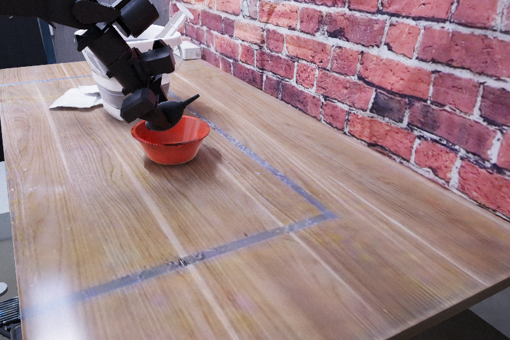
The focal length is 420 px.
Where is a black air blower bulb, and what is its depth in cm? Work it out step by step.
Pixel: (175, 107)
Opposite edges: (161, 102), (181, 118)
Size in the image = √((181 − 161)² + (118 − 102)²) = 26 px
Real size ≈ 4.8 cm
Depth = focal length × real size ÷ size in the image = 420 × 4.8 ÷ 26 = 77.5 cm
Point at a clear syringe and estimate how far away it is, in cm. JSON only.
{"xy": [182, 16], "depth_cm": 100.0}
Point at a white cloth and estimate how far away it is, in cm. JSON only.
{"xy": [71, 99], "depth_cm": 118.7}
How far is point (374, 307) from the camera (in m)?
0.526
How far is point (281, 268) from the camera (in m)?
0.588
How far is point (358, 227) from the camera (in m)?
0.675
